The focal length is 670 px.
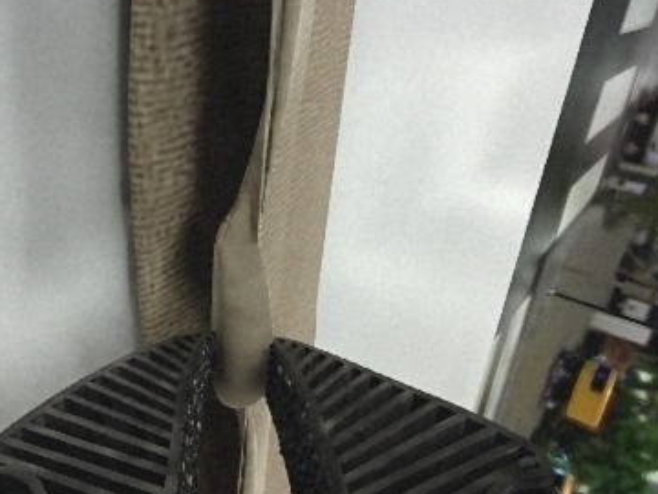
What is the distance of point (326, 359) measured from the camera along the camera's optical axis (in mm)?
110

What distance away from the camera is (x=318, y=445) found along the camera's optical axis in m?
0.087

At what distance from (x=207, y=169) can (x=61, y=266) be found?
38mm

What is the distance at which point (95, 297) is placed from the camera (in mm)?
133

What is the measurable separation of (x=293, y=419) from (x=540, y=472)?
34 mm

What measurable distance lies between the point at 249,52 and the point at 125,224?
0.046 m

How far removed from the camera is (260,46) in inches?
5.71

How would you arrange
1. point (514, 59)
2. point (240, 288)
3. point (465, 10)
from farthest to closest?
point (514, 59), point (465, 10), point (240, 288)

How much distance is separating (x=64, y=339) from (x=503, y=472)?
0.085 meters

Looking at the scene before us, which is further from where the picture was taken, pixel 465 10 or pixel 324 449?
pixel 465 10

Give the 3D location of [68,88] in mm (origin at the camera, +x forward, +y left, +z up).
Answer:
(109, 45, 28)

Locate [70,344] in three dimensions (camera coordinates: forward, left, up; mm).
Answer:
(130, 53, -20)

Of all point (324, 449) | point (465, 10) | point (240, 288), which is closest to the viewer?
point (324, 449)

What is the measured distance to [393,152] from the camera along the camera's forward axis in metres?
0.250

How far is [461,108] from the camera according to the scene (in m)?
0.301

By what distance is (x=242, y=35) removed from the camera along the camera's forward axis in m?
0.138

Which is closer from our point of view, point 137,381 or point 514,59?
point 137,381

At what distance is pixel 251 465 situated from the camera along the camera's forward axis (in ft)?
0.506

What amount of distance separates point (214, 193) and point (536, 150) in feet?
1.157

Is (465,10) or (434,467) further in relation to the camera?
(465,10)

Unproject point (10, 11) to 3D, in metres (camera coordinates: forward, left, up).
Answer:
(0.095, 0.049, 0.036)

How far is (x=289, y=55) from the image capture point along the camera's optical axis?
0.109 meters

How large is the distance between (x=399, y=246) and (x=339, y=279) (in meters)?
0.053
